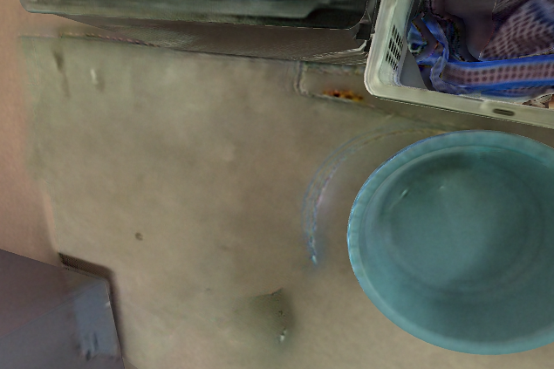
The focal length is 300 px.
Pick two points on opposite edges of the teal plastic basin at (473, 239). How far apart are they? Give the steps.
Real span ≈ 32.3 cm
Edge pixels: (483, 130), (483, 355)
Apparent span = 355 − 130 = 225 px
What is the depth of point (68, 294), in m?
0.80
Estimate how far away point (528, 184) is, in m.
0.45
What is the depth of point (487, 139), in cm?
37.9
